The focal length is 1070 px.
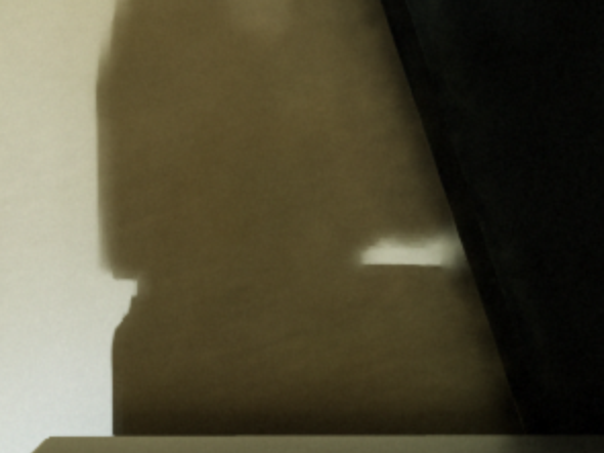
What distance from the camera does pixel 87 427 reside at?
6.29 inches

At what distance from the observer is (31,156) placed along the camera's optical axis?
154 millimetres

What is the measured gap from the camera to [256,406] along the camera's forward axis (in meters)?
0.16

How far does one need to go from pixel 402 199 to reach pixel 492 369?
0.03 metres

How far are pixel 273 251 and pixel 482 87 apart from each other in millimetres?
37

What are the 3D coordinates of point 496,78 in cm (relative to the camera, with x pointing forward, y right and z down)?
(14.5, 2.6, -2.0)

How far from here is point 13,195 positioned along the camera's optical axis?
15.5 cm

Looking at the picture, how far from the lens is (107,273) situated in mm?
156

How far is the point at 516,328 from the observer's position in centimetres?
15.0

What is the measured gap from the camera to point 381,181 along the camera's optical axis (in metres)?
0.15

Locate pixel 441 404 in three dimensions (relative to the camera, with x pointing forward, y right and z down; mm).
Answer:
(156, 21, 26)

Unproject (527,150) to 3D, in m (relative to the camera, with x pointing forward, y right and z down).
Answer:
(0.146, 0.031, -0.010)

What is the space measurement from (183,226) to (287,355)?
0.02 metres

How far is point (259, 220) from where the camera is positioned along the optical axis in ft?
0.50

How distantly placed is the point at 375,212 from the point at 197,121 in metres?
0.03

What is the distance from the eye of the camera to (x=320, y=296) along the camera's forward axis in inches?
6.08

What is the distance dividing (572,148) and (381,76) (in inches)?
1.10

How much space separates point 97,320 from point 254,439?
3.3cm
